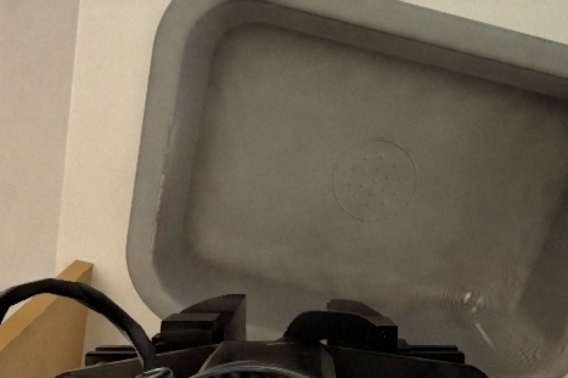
> distance left right from fingers to the surface at (213,139), in cm? Tell me briefly.
The off-center distance of the surface at (213,139) from the gripper centerline is 5 centimeters left.
> Measured only along the gripper's pointing direction, how far away from the fingertips is the surface at (528,84), in cm? Tell me briefly.
The approach depth from the fingertips to the surface at (528,84) is about 9 centimeters.
> How far is the fingertip position from the surface at (82,328), in cm? Tell me briefly.
Measured from the fingertips, the surface at (82,328) is 14 centimeters away.
> Looking down from my wrist, is the surface at (528,84) off to my left? (yes/no)
No.
> Give me the range from the camera to the surface at (213,139). (Unit: cm) Tell me briefly.
From the viewpoint of this photo, the surface at (213,139) is 31 centimeters away.
